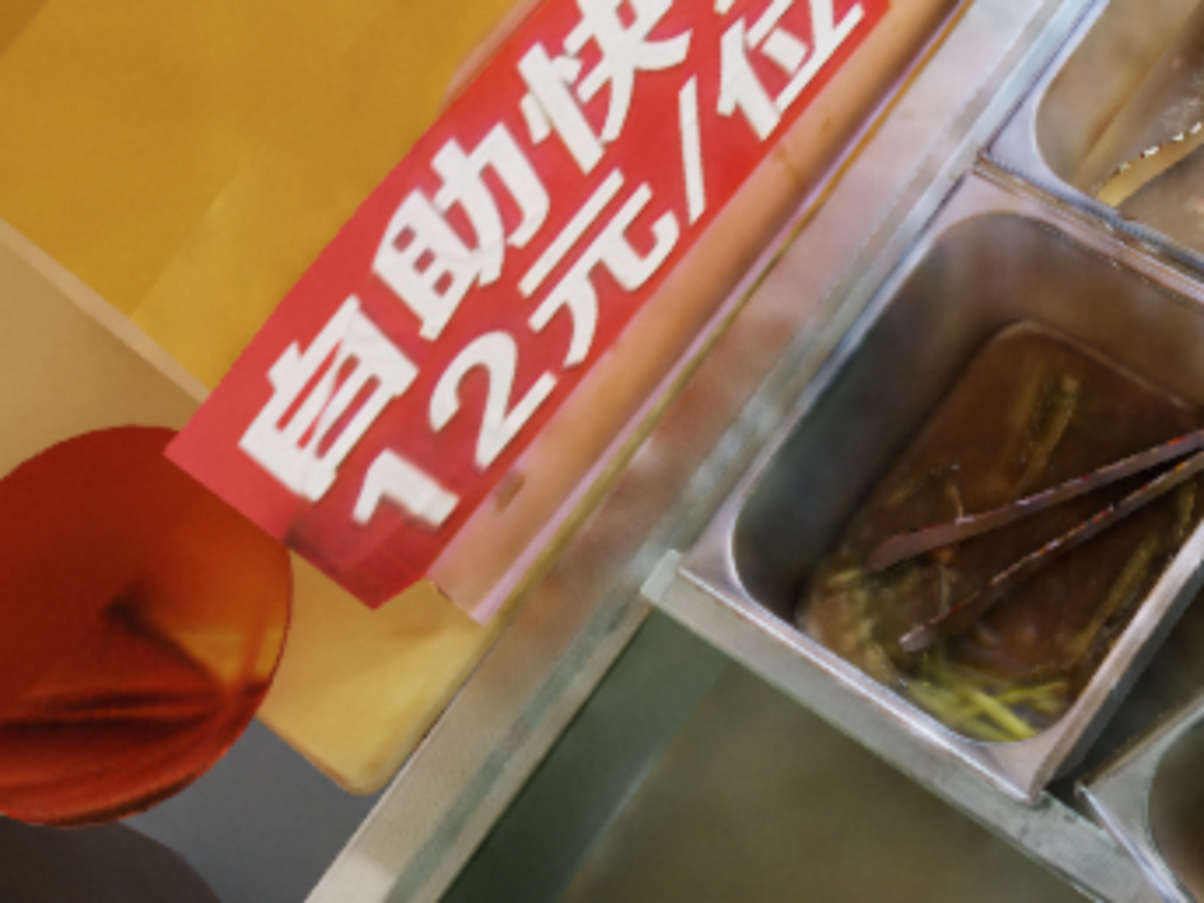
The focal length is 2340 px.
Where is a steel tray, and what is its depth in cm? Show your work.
Position in the image: (1100, 376)
Opposite edges: (857, 692), (1154, 259)
Apparent size = √((1154 − 857)² + (692 − 259)²) = 525 px
Actual size ≈ 32.4 cm
Distance = focal length × actual size ÷ apparent size = 2340 × 32.4 ÷ 525 = 144.4 cm
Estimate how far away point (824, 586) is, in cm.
155.6
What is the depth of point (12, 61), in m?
1.204
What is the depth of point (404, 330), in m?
1.304
